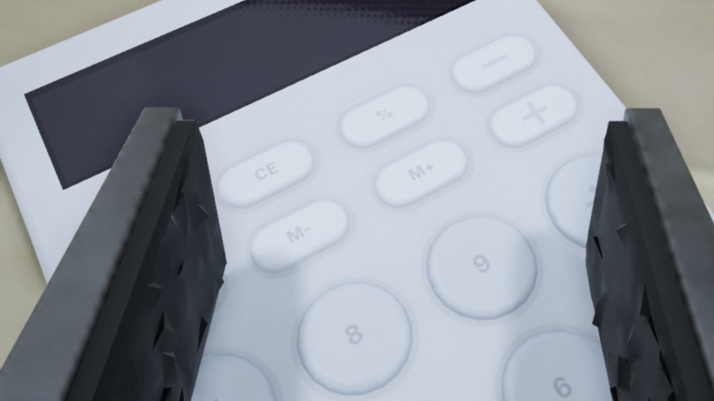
is it lined up with the surface at <557, 200> within 0.05 m or not
Yes.
Is the surface at <226, 131> inside 0.057 m of the manipulator's finger tips?
Yes.
If we only count the gripper's forward direction, how far is the surface at <582, 86> from the fingertips? Measure in m. Answer in a sentence.
Along the gripper's pointing direction, the surface at <582, 86> lies ahead of the fingertips by 0.033 m.
